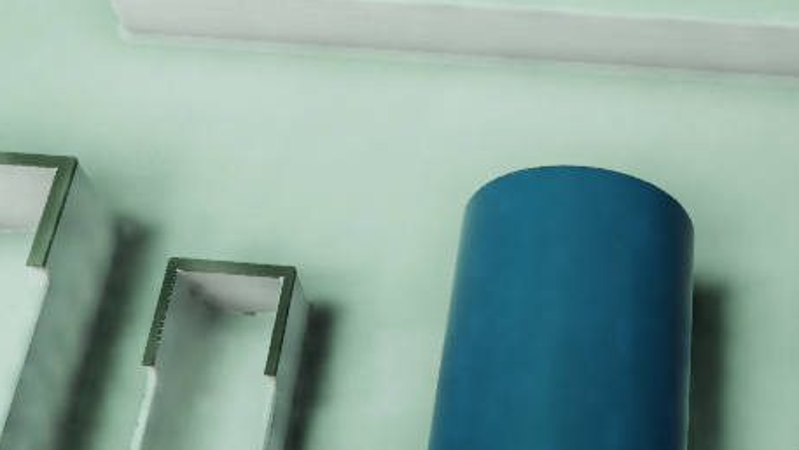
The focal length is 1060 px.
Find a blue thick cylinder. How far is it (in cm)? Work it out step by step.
Position in the image: (607, 284)
Edge pixels: (430, 425), (686, 435)
Size in the image = √((686 - 430)² + (435 - 425)²) = 256 px
Real size ≈ 3.1 cm
Depth = focal length × real size / size in the image = 1060 × 3.1 / 256 = 12.8 cm
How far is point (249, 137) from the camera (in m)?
0.18
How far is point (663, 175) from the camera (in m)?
0.17
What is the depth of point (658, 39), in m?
0.17
